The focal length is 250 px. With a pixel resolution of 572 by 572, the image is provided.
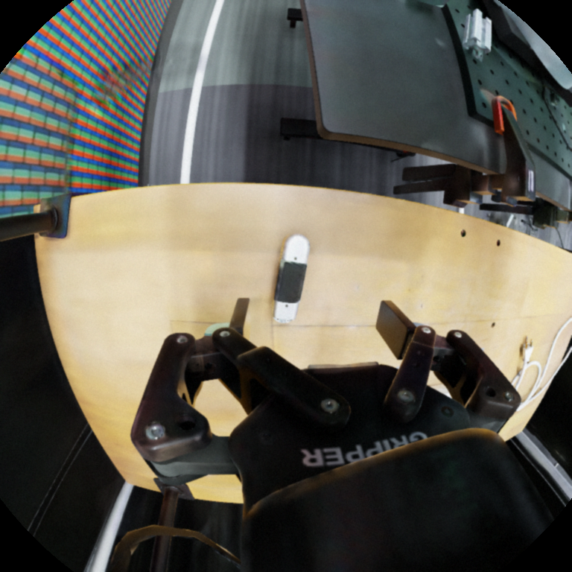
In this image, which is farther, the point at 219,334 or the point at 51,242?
the point at 51,242

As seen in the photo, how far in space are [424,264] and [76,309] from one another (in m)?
0.432

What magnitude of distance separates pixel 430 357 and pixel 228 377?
0.089m

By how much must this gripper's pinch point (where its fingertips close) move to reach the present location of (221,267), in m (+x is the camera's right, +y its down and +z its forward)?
(-0.082, -0.030, 0.070)

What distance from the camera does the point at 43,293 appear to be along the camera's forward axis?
0.731 ft

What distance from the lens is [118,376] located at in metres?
0.265

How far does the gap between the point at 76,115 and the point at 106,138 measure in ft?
0.512

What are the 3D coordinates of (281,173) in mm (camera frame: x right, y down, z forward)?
(-19, -440, 896)

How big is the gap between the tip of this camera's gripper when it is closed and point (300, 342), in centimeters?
11.2

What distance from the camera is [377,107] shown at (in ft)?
0.443

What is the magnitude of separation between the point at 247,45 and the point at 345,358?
4.079ft

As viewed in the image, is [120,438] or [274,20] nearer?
[120,438]

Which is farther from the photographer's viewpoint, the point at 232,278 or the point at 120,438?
the point at 120,438

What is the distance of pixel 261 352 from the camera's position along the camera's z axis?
8.5cm

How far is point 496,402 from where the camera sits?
0.060m

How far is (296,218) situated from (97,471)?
0.609 meters

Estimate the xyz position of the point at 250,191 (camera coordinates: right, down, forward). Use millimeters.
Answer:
(-33, -88, 215)

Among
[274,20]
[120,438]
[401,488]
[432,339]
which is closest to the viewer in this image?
[401,488]

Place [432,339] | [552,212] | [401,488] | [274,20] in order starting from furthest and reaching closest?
[274,20], [552,212], [432,339], [401,488]

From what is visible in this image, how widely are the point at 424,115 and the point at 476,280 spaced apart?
0.231 m

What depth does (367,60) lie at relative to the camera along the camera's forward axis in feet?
0.401

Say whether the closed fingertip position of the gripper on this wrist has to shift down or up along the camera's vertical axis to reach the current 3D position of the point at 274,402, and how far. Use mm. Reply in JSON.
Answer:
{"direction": "down", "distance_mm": 25}

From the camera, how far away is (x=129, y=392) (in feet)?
0.899

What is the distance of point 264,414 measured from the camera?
6.7 centimetres

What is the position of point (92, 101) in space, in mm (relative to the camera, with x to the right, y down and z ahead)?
(-493, -471, 357)

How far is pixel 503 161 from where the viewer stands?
0.148 meters

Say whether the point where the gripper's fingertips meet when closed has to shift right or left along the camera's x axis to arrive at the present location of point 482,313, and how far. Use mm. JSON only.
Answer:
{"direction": "right", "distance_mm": 269}
